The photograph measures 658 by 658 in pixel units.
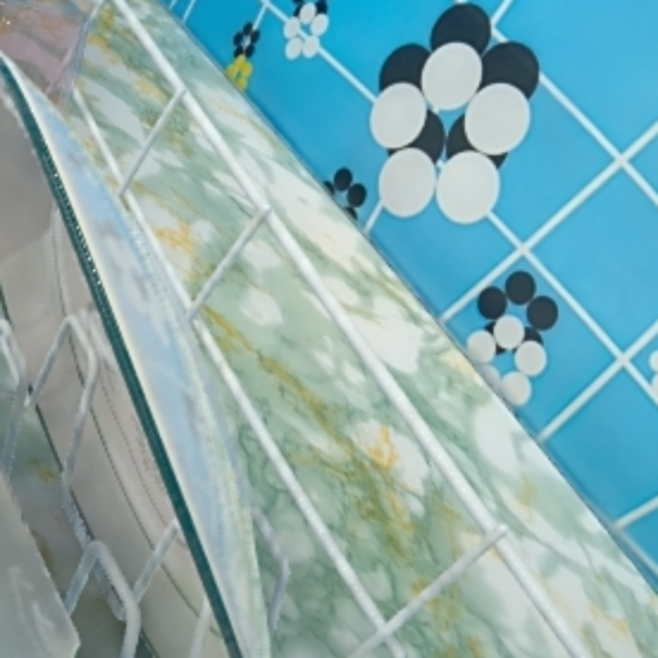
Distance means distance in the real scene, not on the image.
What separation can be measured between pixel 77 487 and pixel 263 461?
103mm

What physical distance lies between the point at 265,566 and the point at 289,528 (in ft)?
0.09

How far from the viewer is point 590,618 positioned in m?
0.39

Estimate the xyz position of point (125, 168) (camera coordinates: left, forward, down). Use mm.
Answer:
(133, 496, -106)

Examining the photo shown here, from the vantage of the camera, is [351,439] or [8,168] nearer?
[8,168]

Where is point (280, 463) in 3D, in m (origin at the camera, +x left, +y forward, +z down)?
(0.017, 0.273, 0.047)

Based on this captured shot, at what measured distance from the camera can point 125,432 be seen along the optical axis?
0.783 feet

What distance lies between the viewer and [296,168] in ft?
2.04

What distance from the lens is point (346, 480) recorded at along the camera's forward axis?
15.00 inches

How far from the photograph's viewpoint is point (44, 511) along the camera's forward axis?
0.28m

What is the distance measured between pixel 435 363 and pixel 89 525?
281 millimetres

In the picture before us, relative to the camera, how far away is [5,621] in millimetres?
112

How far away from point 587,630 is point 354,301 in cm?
25.3

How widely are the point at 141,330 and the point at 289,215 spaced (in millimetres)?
445

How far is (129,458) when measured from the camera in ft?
0.81

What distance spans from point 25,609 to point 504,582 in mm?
306

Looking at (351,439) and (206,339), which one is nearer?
(206,339)

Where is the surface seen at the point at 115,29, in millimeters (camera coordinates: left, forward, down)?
(196, 661, -271)

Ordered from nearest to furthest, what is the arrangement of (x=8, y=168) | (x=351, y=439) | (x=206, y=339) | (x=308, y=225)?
(x=8, y=168)
(x=206, y=339)
(x=351, y=439)
(x=308, y=225)

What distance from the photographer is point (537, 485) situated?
1.514 feet

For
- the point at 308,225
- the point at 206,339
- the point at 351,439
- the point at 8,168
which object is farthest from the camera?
the point at 308,225

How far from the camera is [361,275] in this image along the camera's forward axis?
544 mm
